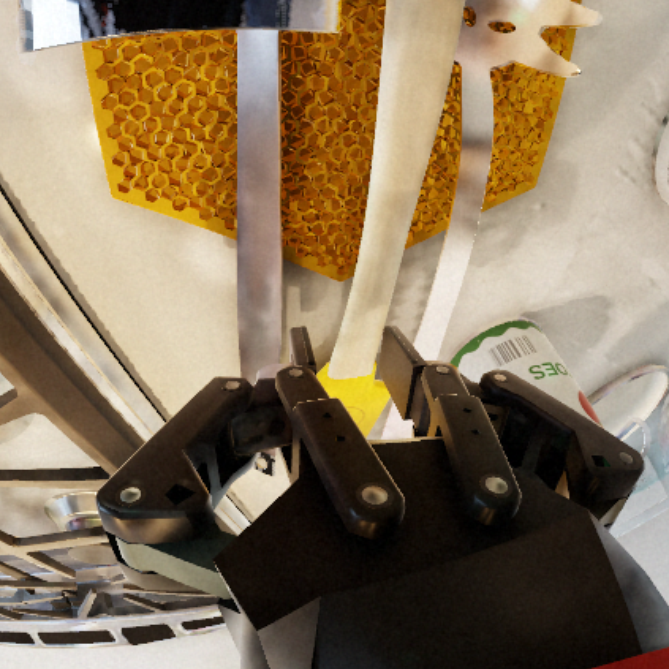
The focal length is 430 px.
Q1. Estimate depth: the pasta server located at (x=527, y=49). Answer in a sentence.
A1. Its depth is about 0.102 m.

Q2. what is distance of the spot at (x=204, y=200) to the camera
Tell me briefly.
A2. Somewhere near 0.139 m.

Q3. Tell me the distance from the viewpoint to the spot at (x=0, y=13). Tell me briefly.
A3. Roughly 0.076 m from the viewpoint.

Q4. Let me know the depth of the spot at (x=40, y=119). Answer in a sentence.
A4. It's 0.105 m away.

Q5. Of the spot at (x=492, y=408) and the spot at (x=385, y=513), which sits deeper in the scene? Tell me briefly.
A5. The spot at (x=492, y=408), by depth.

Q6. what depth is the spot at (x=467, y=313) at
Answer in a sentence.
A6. That's 0.225 m.

